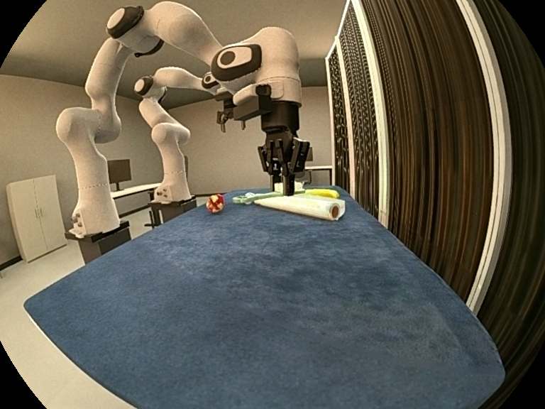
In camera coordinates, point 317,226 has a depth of 19.2 inches.
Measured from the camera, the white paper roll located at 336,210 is 21.5 inches away.
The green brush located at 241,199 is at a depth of 13.6 inches.
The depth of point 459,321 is 5.1 inches.
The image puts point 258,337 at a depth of 6.8 inches.
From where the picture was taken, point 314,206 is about 22.0 inches away.
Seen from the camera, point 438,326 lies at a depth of 5.4 inches.
